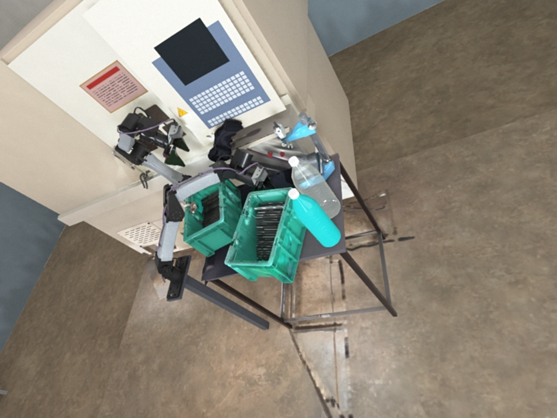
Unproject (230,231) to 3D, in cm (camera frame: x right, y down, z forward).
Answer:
(-20.2, 9.5, 141.3)

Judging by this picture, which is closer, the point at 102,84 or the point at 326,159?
the point at 326,159

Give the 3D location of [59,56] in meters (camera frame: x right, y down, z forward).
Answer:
(-0.907, -0.632, 1.398)

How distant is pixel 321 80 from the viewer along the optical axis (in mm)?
2149

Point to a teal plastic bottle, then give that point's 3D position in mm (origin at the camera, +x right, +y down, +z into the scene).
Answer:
(314,219), at (112, 32, 1060)

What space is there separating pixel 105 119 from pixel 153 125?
53.1 centimetres

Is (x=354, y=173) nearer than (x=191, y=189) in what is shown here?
No

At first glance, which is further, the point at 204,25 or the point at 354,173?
the point at 354,173

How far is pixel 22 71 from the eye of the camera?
146.6 cm

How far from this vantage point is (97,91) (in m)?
1.526

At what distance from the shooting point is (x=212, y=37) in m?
1.172

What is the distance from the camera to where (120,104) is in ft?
5.183

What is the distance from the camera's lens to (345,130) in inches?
94.19

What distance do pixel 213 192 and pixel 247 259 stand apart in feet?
1.539

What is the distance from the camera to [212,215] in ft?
5.069

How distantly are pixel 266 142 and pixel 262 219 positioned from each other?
342mm

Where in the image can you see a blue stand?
(298, 130)

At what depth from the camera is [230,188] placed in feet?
5.221

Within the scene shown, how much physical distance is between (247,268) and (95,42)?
1.079 meters
